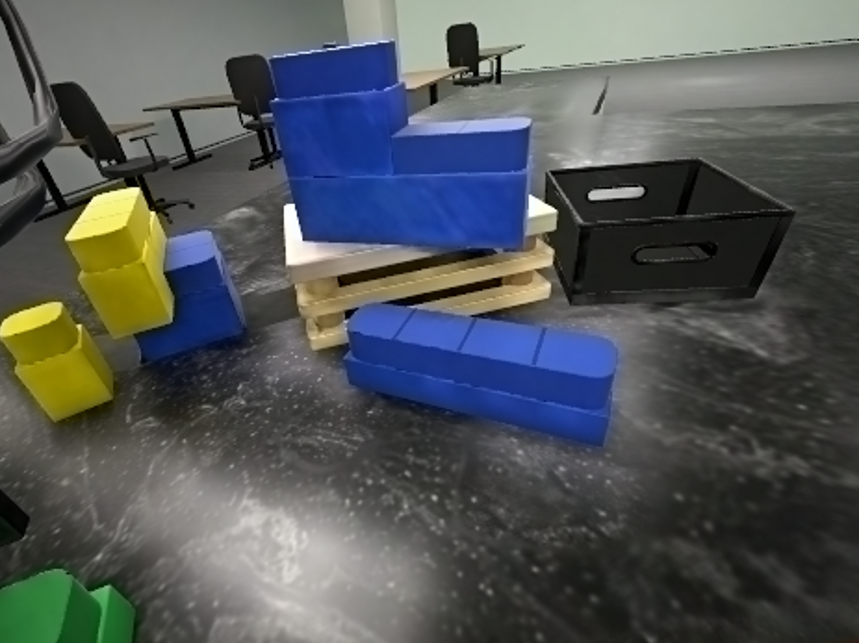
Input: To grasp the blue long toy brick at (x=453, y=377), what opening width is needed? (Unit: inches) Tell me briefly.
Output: 1.8 inches or so.
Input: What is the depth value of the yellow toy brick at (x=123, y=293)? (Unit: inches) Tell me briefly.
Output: Approximately 8.7 inches.
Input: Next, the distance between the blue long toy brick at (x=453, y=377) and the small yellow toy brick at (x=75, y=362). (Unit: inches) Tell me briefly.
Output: About 7.9 inches, straight-line.
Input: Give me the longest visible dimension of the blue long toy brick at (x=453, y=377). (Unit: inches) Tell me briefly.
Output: Roughly 4.7 inches.
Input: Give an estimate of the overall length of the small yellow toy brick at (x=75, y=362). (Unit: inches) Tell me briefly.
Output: I'd put the small yellow toy brick at (x=75, y=362) at 2.5 inches.
